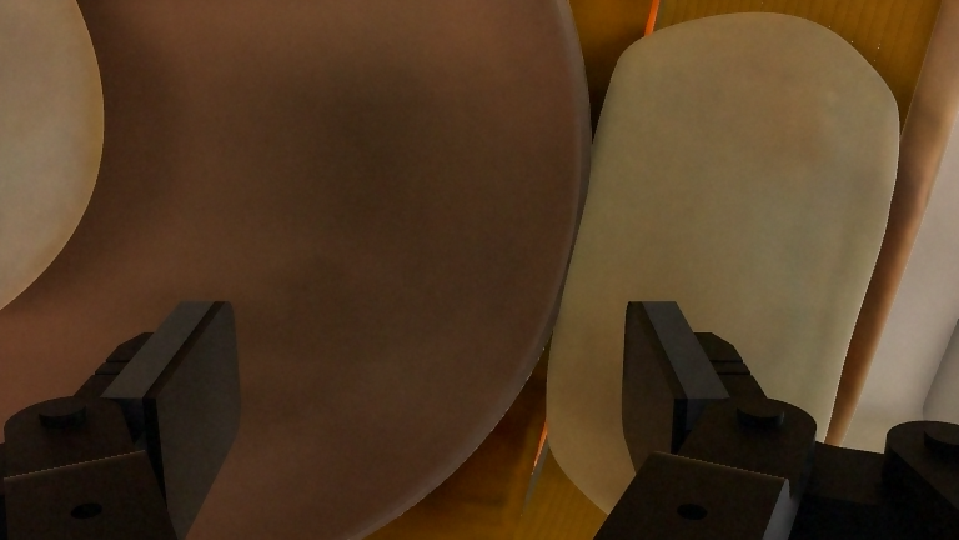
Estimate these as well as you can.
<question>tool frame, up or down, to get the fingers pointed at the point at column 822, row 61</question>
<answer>up</answer>
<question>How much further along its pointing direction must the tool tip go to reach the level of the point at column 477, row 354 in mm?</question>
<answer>75</answer>
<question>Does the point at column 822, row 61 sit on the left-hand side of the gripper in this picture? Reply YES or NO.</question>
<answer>NO</answer>
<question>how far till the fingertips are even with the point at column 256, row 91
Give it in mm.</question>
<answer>77</answer>
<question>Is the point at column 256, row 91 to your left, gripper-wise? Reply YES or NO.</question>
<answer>YES</answer>
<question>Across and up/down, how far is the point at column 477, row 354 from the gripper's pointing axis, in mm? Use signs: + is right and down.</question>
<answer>7, 30</answer>
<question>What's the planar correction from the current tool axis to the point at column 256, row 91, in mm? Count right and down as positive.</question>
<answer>-40, -30</answer>
